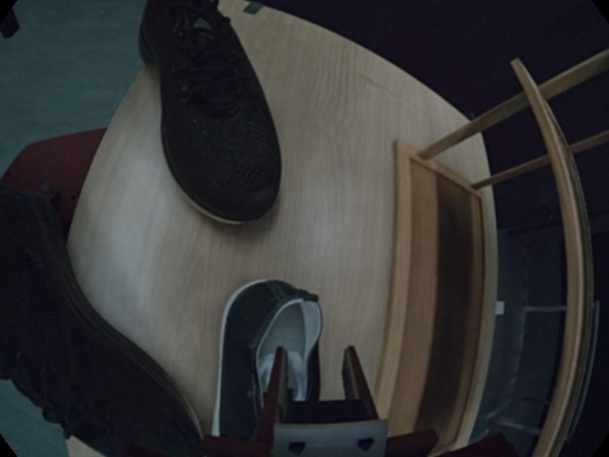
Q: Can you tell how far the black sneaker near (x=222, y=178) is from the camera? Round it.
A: 16 cm
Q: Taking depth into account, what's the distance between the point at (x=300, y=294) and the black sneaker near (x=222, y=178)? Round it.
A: 9 cm
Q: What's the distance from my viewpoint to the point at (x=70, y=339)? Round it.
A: 9 cm
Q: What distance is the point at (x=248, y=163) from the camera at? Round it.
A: 16 cm
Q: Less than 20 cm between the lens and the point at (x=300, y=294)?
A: Yep
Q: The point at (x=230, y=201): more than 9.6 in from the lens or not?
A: Nope
